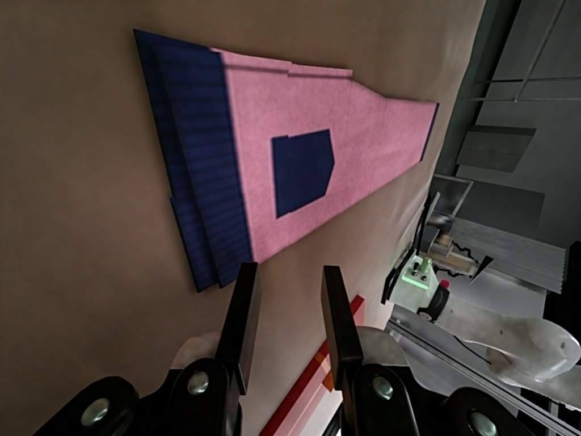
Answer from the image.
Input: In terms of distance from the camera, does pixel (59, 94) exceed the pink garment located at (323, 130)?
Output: No.
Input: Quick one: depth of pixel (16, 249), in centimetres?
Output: Maybe 8.4 cm.
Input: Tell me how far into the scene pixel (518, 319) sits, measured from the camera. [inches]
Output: 20.8 in or so.
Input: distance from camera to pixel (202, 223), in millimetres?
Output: Its depth is about 129 mm.
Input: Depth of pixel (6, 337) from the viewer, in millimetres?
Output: Around 91 mm.
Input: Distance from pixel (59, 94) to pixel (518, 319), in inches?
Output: The distance is about 34.3 in.
